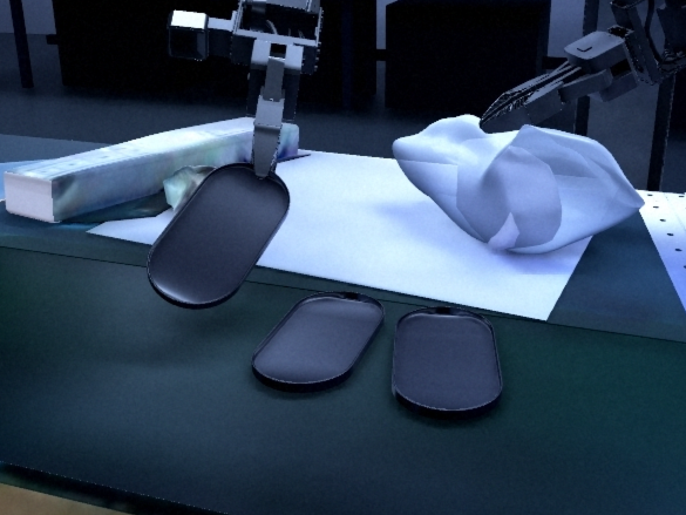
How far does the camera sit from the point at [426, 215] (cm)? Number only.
107.9
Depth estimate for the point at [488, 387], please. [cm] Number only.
70.3
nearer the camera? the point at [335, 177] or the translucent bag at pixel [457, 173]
translucent bag at pixel [457, 173]
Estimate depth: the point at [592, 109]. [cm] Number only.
139.3
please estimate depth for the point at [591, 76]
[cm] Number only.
91.6
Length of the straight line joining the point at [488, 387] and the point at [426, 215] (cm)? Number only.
40.9
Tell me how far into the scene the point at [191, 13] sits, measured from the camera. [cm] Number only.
95.1
